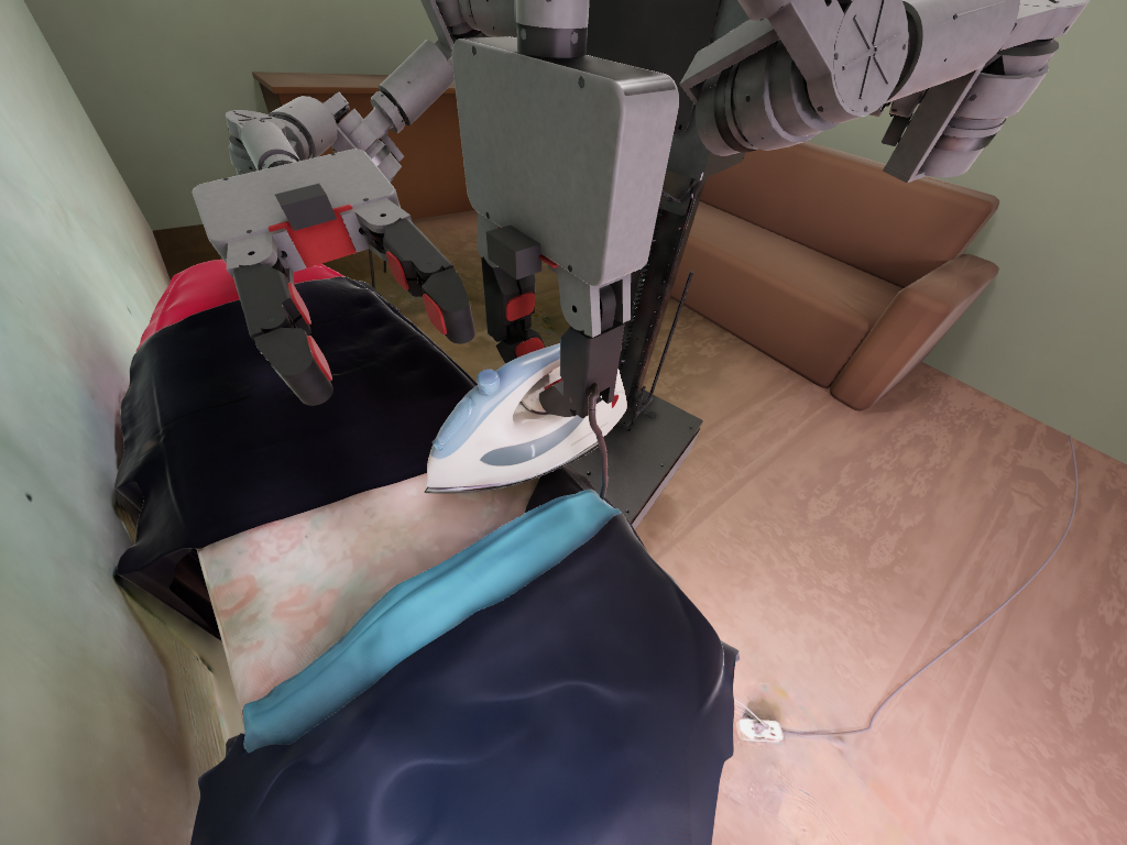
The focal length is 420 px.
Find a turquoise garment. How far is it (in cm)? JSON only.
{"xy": [362, 666], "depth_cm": 31.3}
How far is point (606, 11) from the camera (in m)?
0.56
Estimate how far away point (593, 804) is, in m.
0.28
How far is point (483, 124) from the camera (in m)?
0.31
